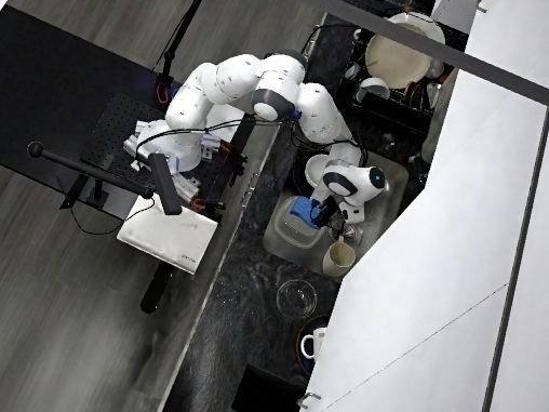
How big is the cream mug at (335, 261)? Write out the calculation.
Actual span ≈ 12.5 cm
Endpoints: (325, 273), (350, 246)
Span in pixels = √((350 − 325)² + (273 − 246)²) = 37 px
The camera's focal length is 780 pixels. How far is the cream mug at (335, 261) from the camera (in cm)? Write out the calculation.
Distance = focal length × actual span ÷ span in pixels = 780 × 12.5 ÷ 37 = 263.5 cm
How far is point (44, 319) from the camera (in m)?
3.169
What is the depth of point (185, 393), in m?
2.265
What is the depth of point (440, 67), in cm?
269.5
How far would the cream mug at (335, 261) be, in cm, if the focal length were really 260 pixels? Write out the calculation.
Distance = focal length × actual span ÷ span in pixels = 260 × 12.5 ÷ 37 = 87.8 cm
